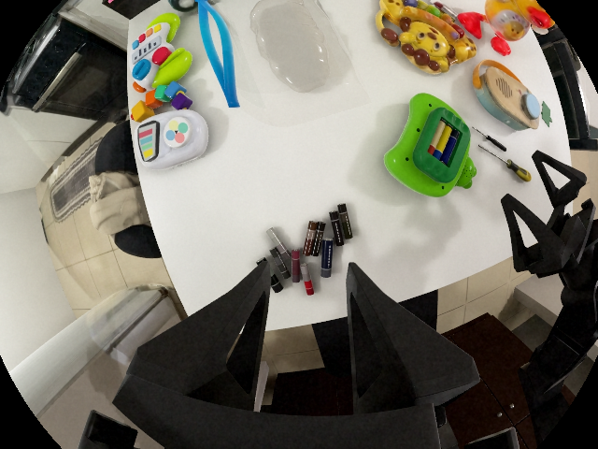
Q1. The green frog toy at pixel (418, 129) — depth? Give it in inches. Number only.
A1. 8.2

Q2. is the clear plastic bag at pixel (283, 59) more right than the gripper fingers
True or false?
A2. false

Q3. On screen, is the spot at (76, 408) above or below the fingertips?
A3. below

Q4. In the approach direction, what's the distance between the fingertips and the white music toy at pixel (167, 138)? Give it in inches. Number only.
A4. 6.3

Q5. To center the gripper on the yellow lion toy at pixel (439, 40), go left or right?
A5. right

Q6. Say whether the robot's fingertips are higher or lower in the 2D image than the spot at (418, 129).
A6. lower

